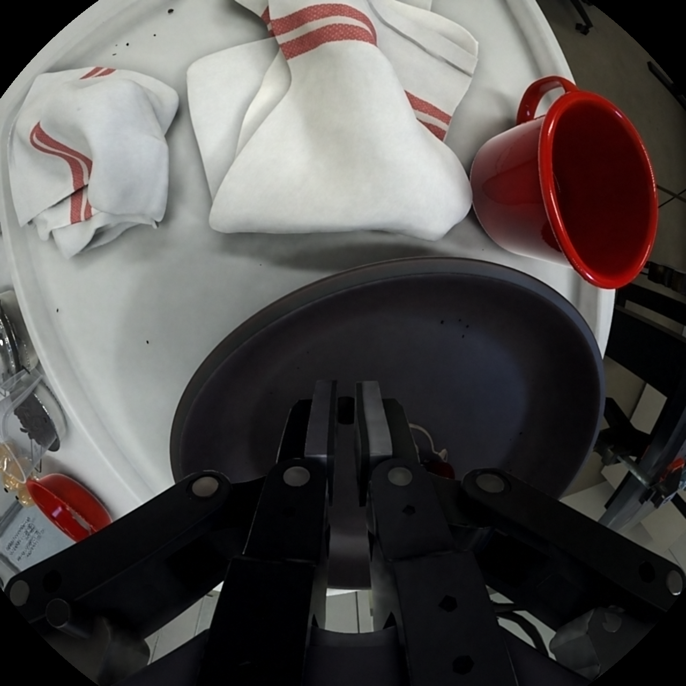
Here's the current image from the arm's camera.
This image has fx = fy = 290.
which nearer the red cup at column 589, row 154 or the spot at pixel column 80, row 485 = red cup at column 589, row 154
the striped towel at column 310, row 159–the red cup at column 589, row 154 distance (metres) = 0.158
more distant of the spot at pixel column 128, row 302 / the striped towel at column 310, row 159 = spot at pixel column 128, row 302
the spot at pixel column 196, row 78 camera range (metres) = 0.098
farther item, the spot at pixel column 489, row 446 vs the spot at pixel column 337, row 200 = spot at pixel column 489, row 446
